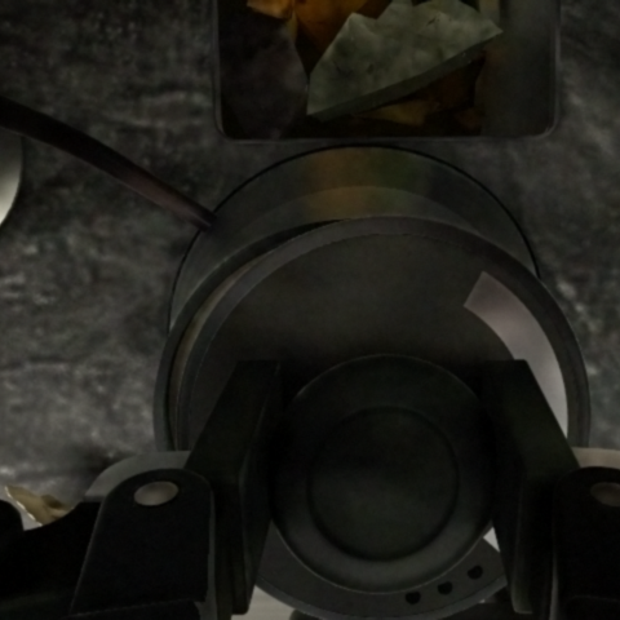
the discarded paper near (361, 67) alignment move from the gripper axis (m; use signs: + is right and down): -0.01, -0.07
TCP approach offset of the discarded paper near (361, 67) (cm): 37
